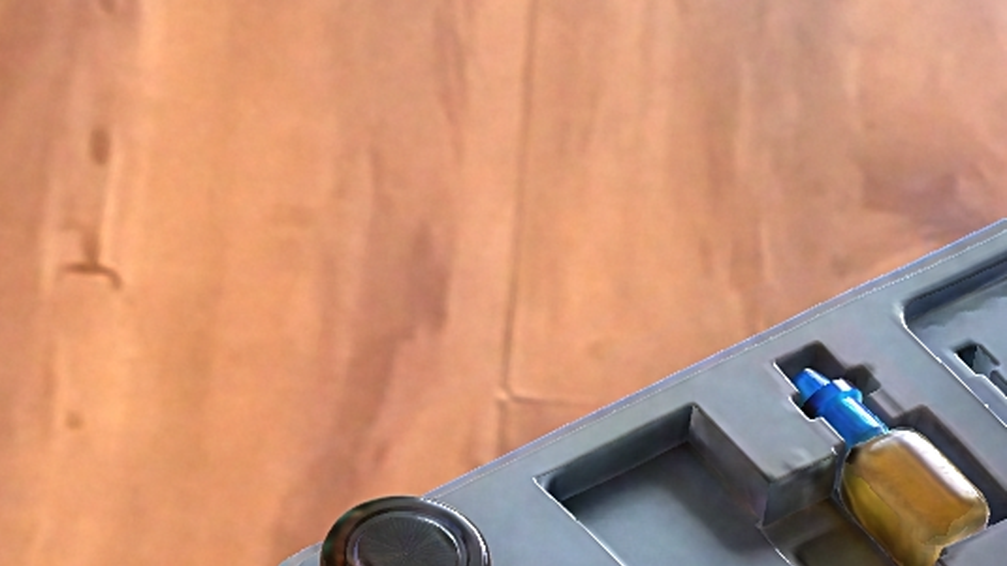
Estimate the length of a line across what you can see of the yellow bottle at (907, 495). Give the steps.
Actual span ≈ 2.3 cm
Endpoints: (869, 534), (946, 457)
Apparent span = √((946 − 869)² + (534 − 457)²) = 109 px
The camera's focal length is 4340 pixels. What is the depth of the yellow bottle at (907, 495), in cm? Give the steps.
Depth = focal length × actual span / apparent span = 4340 × 2.3 / 109 = 91.6 cm
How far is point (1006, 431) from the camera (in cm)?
94.0
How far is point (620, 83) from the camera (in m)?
1.150
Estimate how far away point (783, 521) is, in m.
0.937
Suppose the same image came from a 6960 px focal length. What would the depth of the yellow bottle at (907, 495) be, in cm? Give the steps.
Depth = focal length × actual span / apparent span = 6960 × 2.3 / 109 = 146.9 cm
